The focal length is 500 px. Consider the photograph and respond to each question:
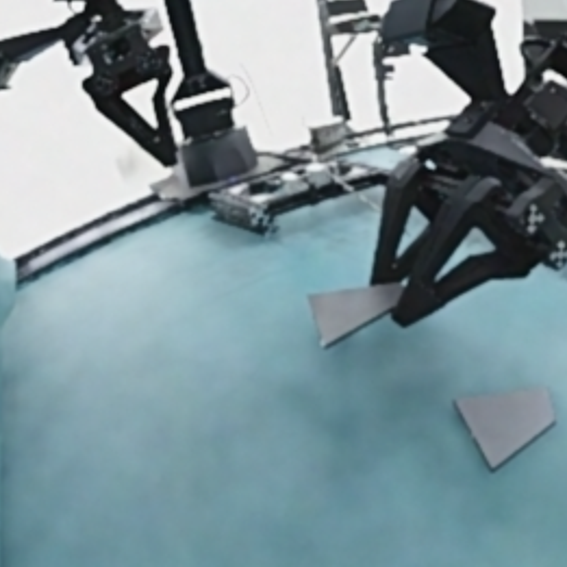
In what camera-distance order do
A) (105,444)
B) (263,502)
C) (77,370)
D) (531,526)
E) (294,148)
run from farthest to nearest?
(294,148) > (77,370) > (105,444) > (263,502) > (531,526)

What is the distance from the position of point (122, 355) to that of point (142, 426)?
0.113m

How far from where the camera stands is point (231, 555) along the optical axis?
8.19 inches

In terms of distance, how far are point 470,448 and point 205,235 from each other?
0.489 m

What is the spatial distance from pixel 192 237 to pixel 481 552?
1.818ft

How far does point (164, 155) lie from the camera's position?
0.374m

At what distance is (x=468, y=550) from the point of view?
178 mm

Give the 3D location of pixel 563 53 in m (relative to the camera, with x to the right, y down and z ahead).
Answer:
(0.167, -0.165, 0.271)

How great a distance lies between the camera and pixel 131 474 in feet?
0.909

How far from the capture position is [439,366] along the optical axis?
0.981 feet

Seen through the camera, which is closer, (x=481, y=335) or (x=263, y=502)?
(x=263, y=502)

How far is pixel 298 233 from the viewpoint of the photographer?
1.887 feet

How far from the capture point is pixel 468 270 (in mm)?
267

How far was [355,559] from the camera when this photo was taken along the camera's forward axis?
190 mm

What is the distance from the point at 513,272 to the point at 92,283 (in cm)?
51.3

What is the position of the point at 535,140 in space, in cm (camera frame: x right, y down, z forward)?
(14.4, -9.5, 26.9)

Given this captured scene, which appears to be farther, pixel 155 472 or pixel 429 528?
pixel 155 472
